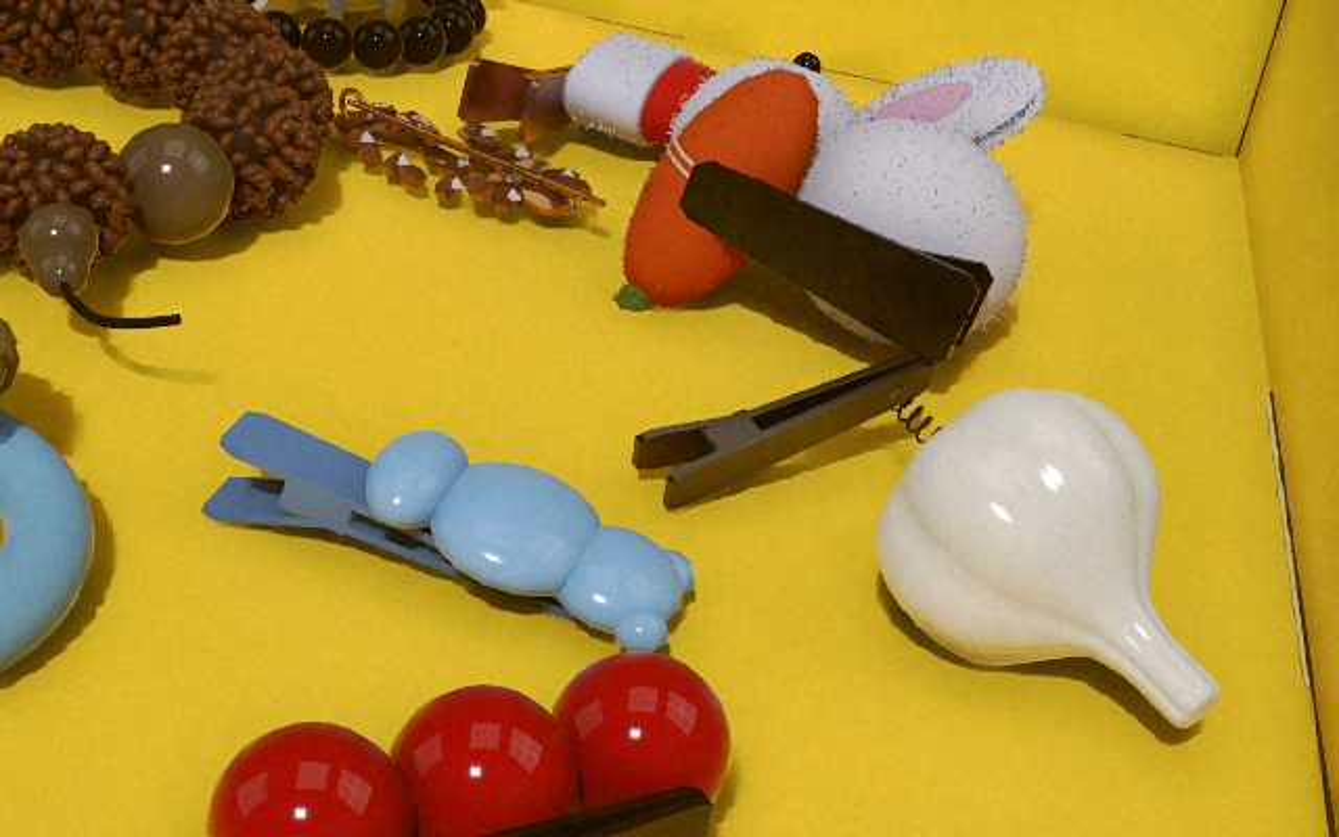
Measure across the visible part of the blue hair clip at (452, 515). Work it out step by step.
Actual size ≈ 5.6 cm
Edges: (220, 442), (689, 590)
Size in pixels = √((689 − 220)² + (590 − 442)²) = 492 px
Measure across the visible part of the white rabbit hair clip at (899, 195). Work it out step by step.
Actual size ≈ 5.3 cm
Edges: (663, 156), (1028, 217)
Size in pixels = √((1028 − 663)² + (217 − 156)²) = 370 px
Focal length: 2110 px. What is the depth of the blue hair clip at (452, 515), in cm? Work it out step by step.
Distance from the camera = focal length × actual size / size in pixels = 2110 × 5.6 / 492 = 24.0 cm
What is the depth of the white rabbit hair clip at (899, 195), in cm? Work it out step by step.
Distance from the camera = focal length × actual size / size in pixels = 2110 × 5.3 / 370 = 30.2 cm
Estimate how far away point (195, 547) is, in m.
0.240
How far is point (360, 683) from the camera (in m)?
0.223
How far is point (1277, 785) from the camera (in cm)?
23.3
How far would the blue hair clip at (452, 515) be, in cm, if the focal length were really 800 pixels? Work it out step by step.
Distance from the camera = focal length × actual size / size in pixels = 800 × 5.6 / 492 = 9.1 cm
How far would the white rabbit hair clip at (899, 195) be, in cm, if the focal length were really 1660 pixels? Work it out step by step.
Distance from the camera = focal length × actual size / size in pixels = 1660 × 5.3 / 370 = 23.8 cm
